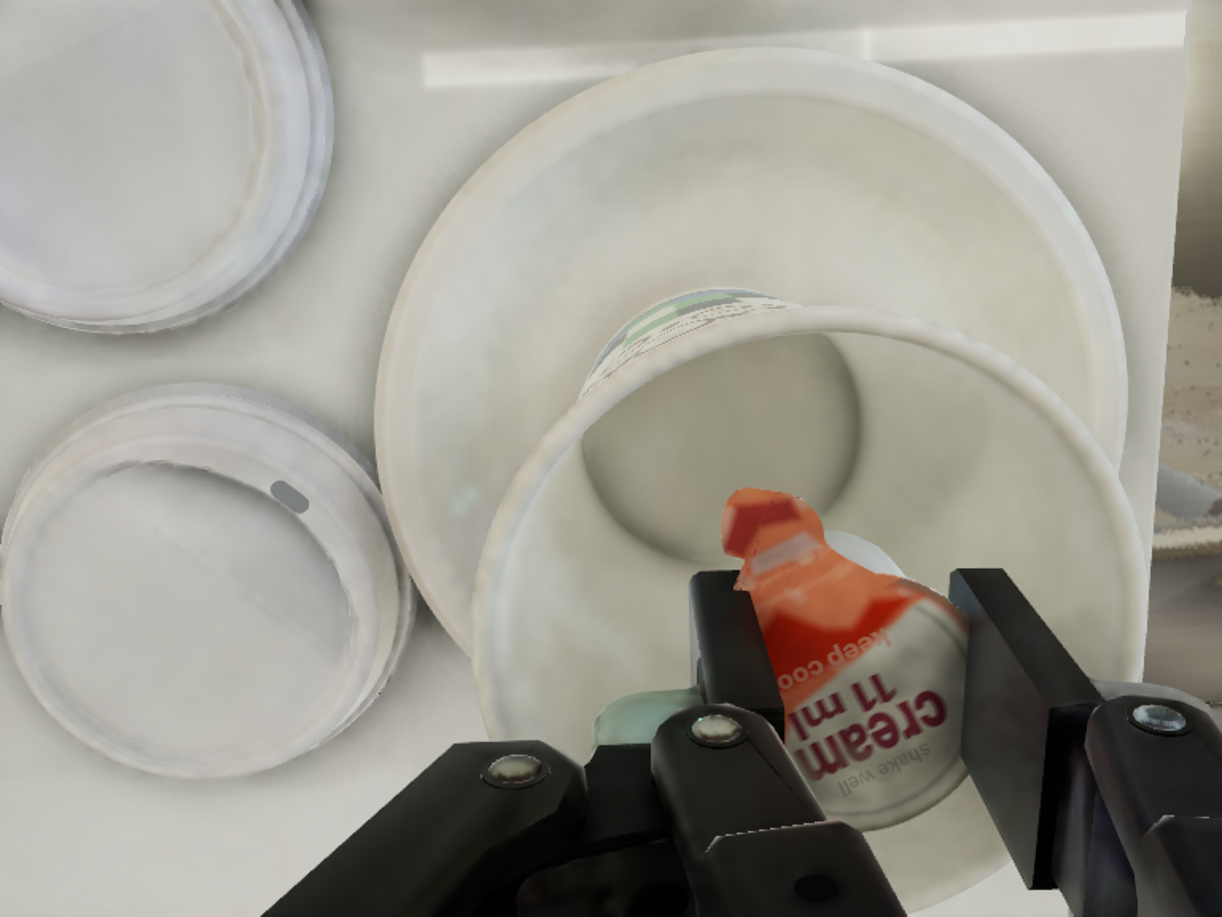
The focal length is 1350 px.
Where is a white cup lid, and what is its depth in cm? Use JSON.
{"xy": [260, 564], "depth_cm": 27.6}
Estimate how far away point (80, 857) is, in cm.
31.2
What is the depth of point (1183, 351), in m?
0.465
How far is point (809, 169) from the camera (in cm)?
26.9
